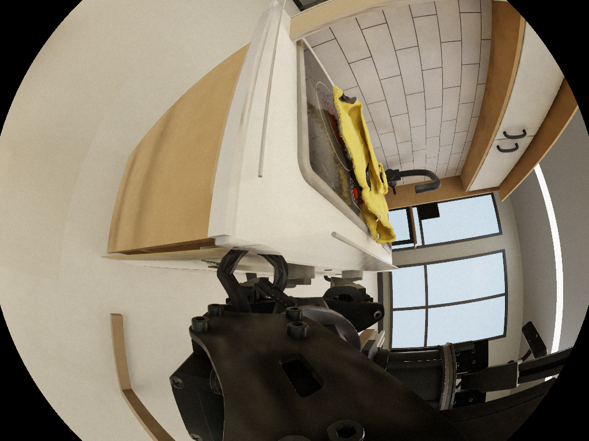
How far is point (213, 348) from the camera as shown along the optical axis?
35mm

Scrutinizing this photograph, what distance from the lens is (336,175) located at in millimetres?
179

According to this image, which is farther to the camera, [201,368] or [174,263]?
[174,263]

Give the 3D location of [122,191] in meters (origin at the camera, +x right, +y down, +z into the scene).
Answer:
(-0.398, -0.067, 0.371)

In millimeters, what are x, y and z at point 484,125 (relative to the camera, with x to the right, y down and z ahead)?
(392, -197, 279)

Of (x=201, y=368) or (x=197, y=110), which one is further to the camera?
(x=197, y=110)

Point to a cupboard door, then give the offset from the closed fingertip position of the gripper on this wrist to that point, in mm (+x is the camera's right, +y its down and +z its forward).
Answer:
[496,165], offset (508, -201, 172)

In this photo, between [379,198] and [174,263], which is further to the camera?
[379,198]

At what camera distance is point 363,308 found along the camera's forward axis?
11.1 cm

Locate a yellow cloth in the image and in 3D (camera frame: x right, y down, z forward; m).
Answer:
[352, 111], at (0.077, -0.145, 0.248)

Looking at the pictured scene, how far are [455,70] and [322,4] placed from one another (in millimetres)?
235

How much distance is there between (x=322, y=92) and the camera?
0.197m

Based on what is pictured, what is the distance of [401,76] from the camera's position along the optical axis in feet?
0.831

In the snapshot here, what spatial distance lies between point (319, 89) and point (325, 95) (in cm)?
2.0

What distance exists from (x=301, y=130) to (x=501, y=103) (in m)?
0.365

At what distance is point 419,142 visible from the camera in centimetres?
41.5

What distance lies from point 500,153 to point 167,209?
63.0cm

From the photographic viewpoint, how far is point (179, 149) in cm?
21.3

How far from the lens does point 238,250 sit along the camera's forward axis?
0.073 m
